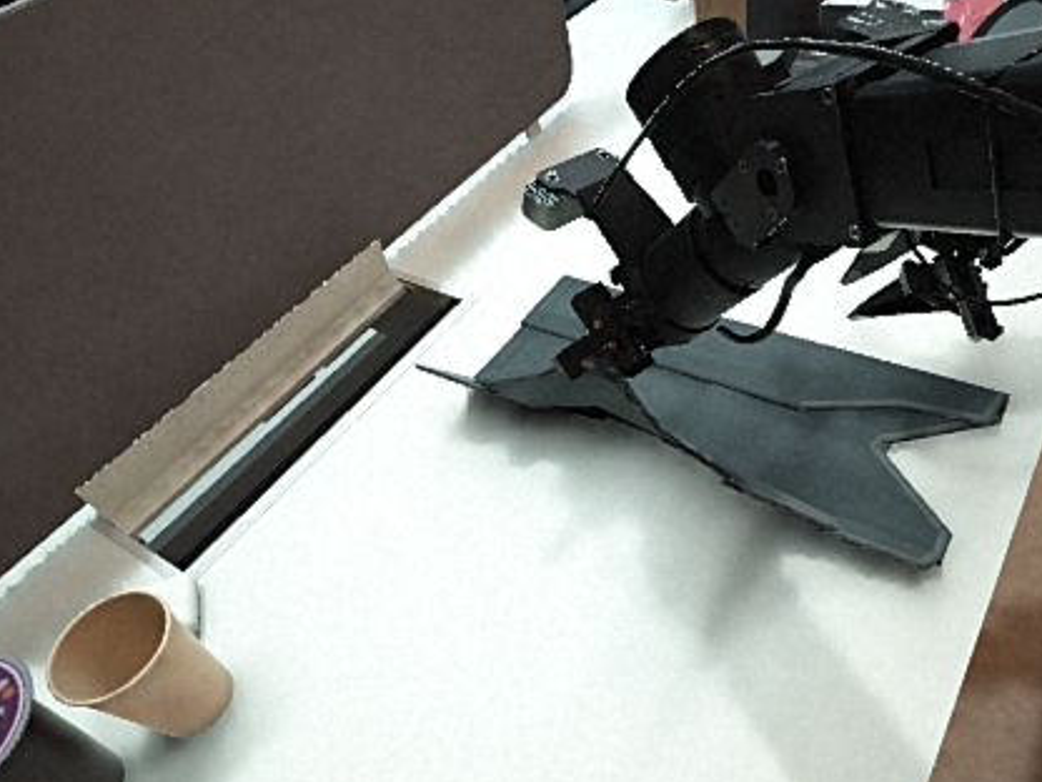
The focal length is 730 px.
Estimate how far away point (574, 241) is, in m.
0.796
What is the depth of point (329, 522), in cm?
59.7
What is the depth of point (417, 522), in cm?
58.5
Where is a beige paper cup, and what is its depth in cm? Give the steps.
Location: (101, 665)
Edge pixels: (127, 721), (163, 599)
Apparent span = √((163 - 127)² + (721 - 599)²) = 127 px
Physical span ≈ 7.6 cm
Depth = focal length × physical span / apparent span = 730 × 7.6 / 127 = 43.7 cm
